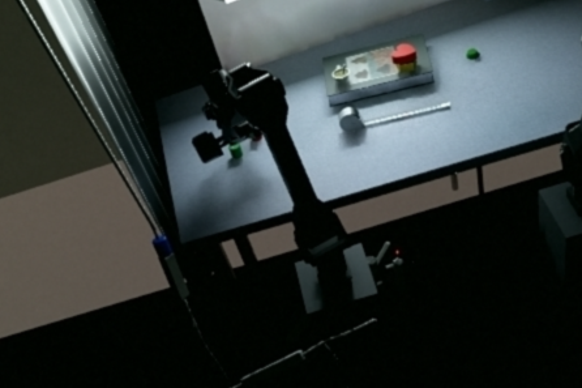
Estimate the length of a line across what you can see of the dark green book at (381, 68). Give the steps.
Physical size ≈ 25.1 cm
Endpoints: (325, 83), (429, 57)
Apparent size = √((429 − 325)² + (83 − 57)²) = 107 px
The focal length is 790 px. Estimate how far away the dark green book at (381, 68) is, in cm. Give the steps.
Distance from the camera = focal length × physical size ÷ apparent size = 790 × 25.1 ÷ 107 = 185.3 cm
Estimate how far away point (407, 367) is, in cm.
227.7
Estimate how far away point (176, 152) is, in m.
1.942
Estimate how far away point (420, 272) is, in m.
2.487
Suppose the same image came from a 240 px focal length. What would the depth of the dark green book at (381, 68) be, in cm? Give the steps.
Distance from the camera = focal length × physical size ÷ apparent size = 240 × 25.1 ÷ 107 = 56.3 cm
